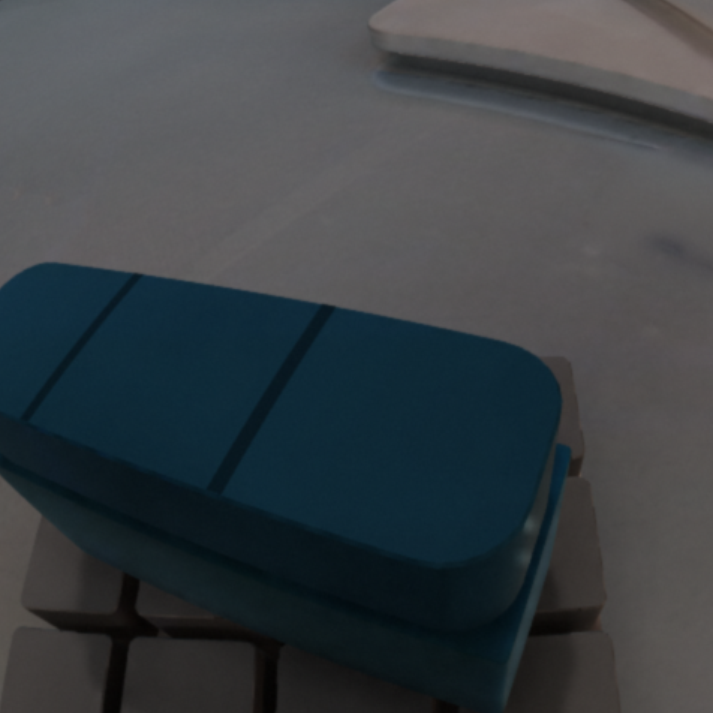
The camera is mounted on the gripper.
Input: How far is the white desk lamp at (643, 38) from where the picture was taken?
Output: 27.0 cm
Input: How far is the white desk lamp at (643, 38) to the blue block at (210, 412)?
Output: 30.7 cm
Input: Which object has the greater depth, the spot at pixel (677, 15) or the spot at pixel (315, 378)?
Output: the spot at pixel (677, 15)
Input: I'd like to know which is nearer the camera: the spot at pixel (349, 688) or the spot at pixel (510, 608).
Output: the spot at pixel (510, 608)
